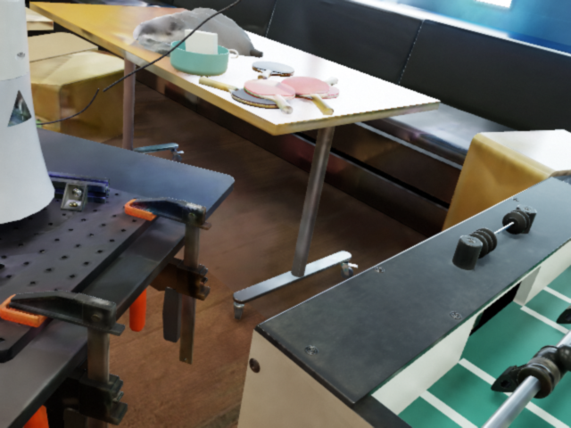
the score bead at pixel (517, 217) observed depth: 72.3 cm
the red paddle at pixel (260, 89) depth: 146.1 cm
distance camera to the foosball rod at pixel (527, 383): 52.6 cm
